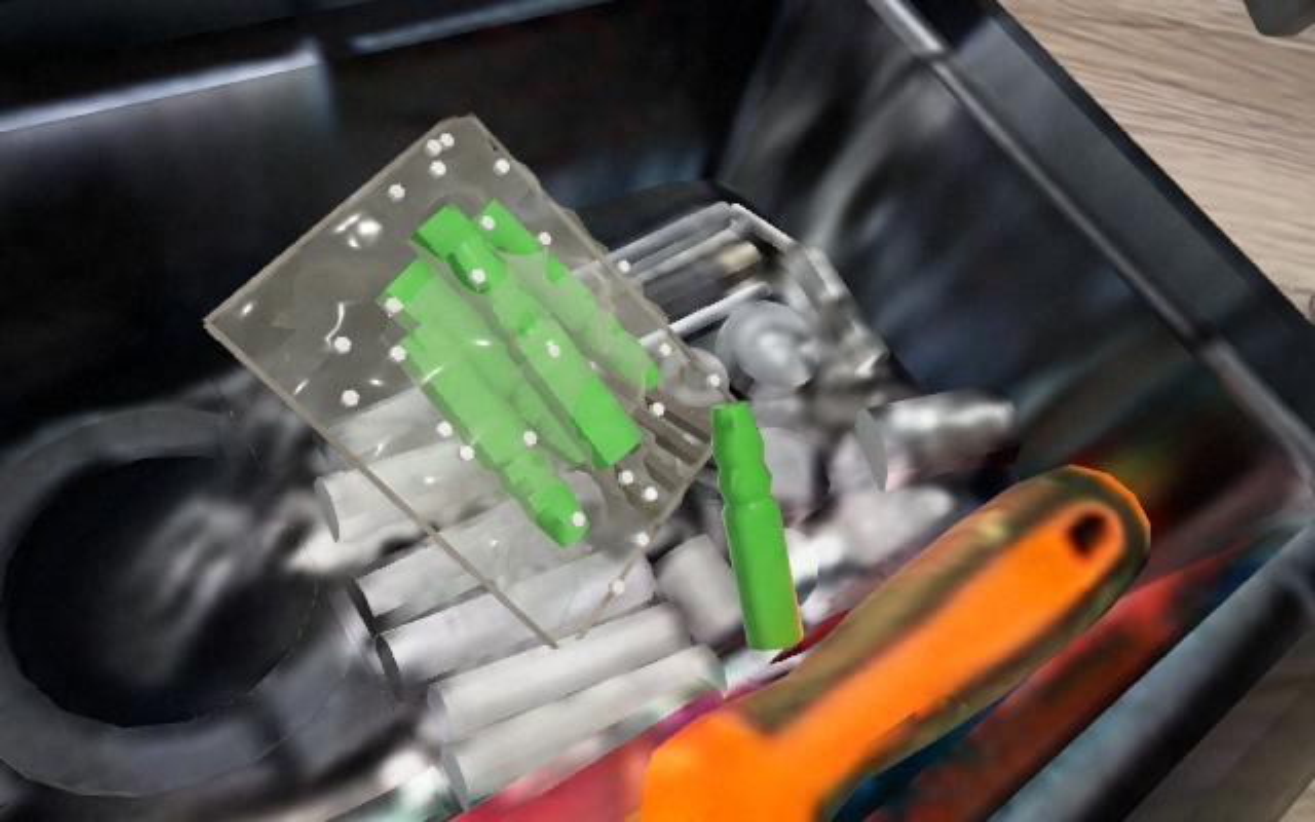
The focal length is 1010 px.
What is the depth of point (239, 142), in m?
0.101
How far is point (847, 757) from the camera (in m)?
0.099
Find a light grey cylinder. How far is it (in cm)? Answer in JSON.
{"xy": [471, 701], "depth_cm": 10.1}
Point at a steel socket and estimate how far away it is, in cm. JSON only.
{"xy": [968, 428], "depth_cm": 13.3}
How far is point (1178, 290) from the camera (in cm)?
12.1
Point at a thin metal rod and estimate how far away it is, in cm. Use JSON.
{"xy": [703, 323], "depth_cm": 14.4}
